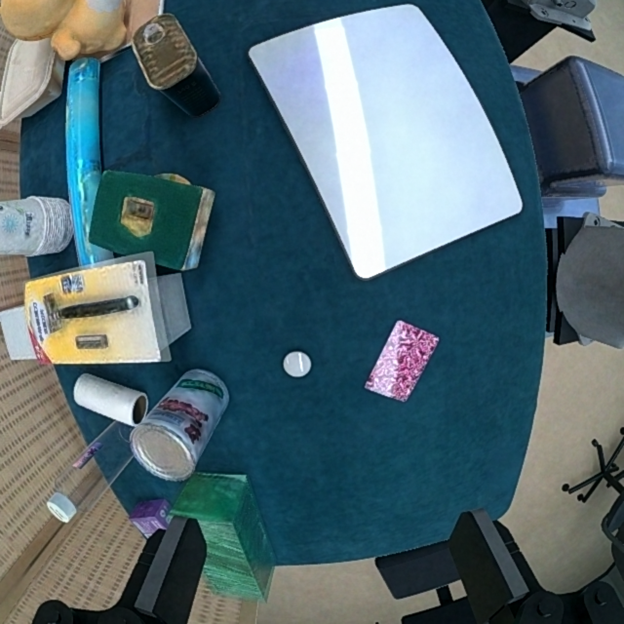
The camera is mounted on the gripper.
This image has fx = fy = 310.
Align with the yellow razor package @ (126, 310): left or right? left
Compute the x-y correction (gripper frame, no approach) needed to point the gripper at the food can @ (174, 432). left 12.1 centimetres, then down 6.2 centimetres
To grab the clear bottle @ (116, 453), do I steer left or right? left
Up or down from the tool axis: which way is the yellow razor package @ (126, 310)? up
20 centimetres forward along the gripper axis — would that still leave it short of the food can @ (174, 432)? nope
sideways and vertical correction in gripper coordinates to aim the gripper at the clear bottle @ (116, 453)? left 25.2 centimetres, then down 15.5 centimetres
